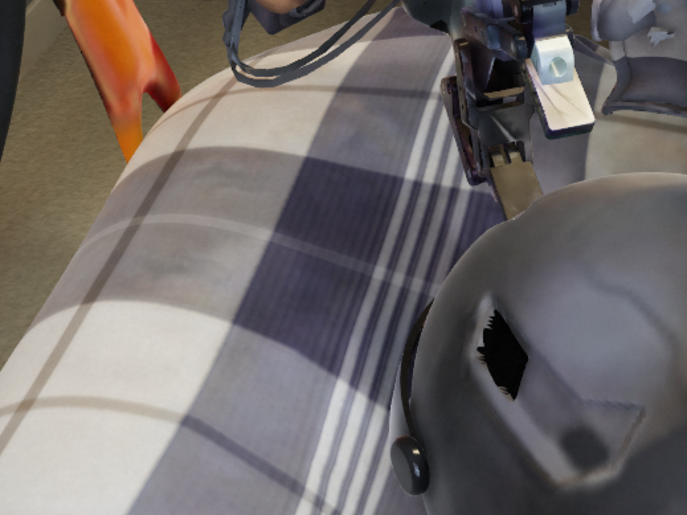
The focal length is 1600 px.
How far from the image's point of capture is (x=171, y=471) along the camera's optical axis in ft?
2.29

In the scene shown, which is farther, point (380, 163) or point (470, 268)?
point (380, 163)

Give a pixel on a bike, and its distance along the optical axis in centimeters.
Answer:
(4,1), 164.6 centimeters

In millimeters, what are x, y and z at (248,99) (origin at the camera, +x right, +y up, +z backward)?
(-59, 97, -987)

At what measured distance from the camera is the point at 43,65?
2.41 metres

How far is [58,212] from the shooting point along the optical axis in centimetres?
207.9

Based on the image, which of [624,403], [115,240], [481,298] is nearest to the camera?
[624,403]

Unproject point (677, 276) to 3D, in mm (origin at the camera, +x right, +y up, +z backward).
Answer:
(126, -7, -601)

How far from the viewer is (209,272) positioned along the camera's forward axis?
82.5 cm

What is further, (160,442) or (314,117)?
(314,117)

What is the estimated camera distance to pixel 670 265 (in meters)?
0.61

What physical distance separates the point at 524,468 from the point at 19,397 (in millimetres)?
280

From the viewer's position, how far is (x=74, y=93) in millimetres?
2334

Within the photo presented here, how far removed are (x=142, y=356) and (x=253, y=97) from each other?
0.27 meters

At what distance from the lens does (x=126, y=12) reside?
1211mm

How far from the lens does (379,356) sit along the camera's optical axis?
79.9cm

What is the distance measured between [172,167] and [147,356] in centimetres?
18.7

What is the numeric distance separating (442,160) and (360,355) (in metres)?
0.16
